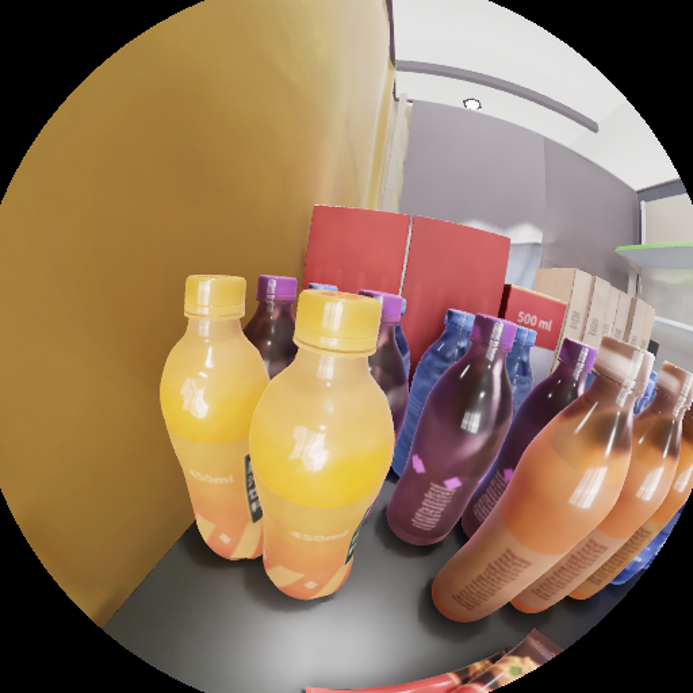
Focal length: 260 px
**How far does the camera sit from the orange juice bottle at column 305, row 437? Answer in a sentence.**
The depth of the orange juice bottle at column 305, row 437 is 79 mm.

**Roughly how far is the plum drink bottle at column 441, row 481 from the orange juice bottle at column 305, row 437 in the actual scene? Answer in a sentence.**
The straight-line distance between the plum drink bottle at column 441, row 481 and the orange juice bottle at column 305, row 437 is 129 mm.

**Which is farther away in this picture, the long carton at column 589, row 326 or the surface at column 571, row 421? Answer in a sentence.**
Given the long carton at column 589, row 326 and the surface at column 571, row 421, the farther one from the lens is the long carton at column 589, row 326.

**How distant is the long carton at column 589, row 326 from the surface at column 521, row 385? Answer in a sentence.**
Measured in 3D, the distance from the surface at column 521, row 385 to the long carton at column 589, row 326 is 153 mm.

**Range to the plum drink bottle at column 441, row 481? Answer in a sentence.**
The scene depth at the plum drink bottle at column 441, row 481 is 156 mm.

